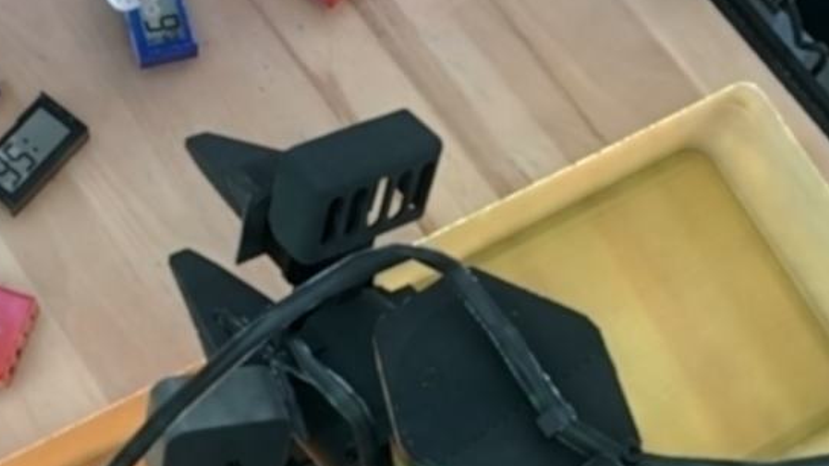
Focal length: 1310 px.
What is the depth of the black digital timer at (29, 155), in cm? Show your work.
True size ≈ 3.4 cm
Opposite edges: (5, 132), (53, 177)
Size in the image = √((53 − 5)² + (177 − 132)²) = 66 px
Depth = focal length × true size ÷ size in the image = 1310 × 3.4 ÷ 66 = 67.5 cm
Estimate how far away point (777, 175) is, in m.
0.693
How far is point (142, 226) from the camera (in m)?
0.693
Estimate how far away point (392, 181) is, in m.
0.410
